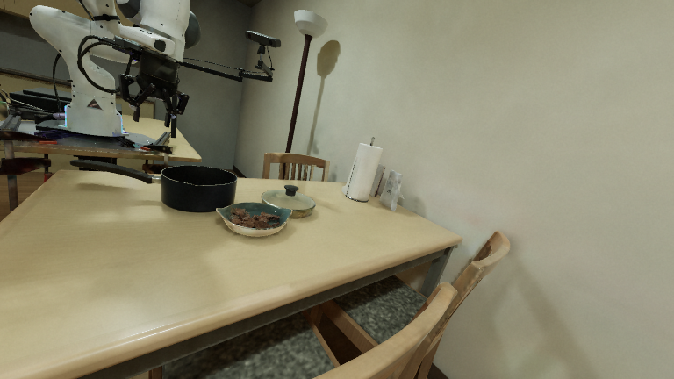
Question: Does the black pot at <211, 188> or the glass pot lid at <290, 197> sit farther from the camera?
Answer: Checking the black pot at <211, 188> against the glass pot lid at <290, 197>, the farther from the camera turns out to be the glass pot lid.

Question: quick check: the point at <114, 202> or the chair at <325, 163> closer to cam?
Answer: Weighing the point at <114, 202> against the chair at <325, 163> for camera distance, the nearer is the point at <114, 202>.

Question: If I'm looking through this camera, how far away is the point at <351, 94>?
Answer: The point at <351, 94> lies at roughly 157.9 centimeters from the camera.

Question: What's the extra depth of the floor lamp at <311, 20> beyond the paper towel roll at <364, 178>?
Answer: Compared with the paper towel roll at <364, 178>, the floor lamp at <311, 20> is farther from the lens by 42.3 centimeters.

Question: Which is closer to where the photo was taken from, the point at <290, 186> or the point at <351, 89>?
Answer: Between the point at <290, 186> and the point at <351, 89>, the lens is nearest to the point at <290, 186>.

